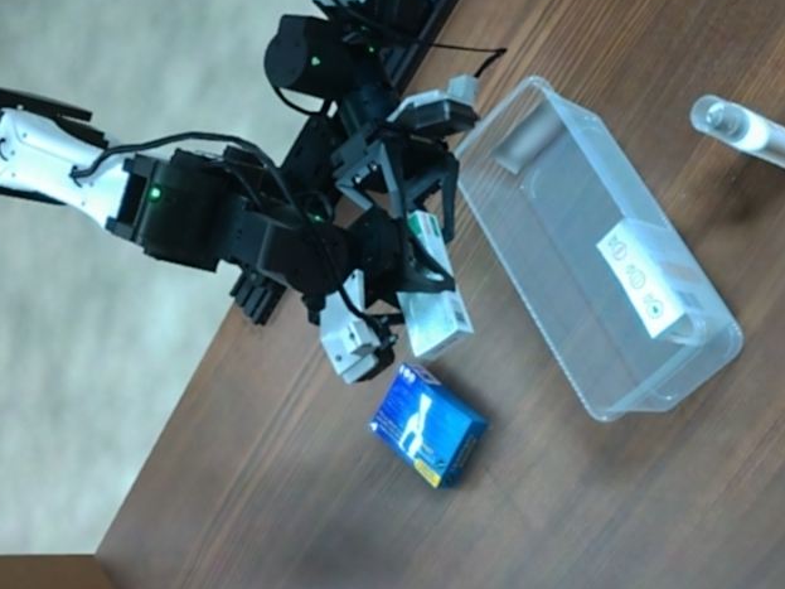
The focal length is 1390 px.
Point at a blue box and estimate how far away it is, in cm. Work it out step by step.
Location: (442, 447)
Edge pixels: (388, 391), (467, 460)
Size in pixels = √((467 − 388)² + (460 − 391)²) = 105 px
Physical size ≈ 11.3 cm
Depth = focal length × physical size / size in pixels = 1390 × 11.3 / 105 = 149.6 cm
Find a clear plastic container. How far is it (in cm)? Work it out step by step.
Location: (553, 177)
Edge pixels: (492, 112), (683, 398)
Size in pixels = √((683 − 492)² + (398 − 112)²) = 344 px
Physical size ≈ 32.3 cm
Depth = focal length × physical size / size in pixels = 1390 × 32.3 / 344 = 130.5 cm
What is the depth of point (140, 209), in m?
1.065
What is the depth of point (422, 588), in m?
1.428
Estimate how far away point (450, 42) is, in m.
1.508
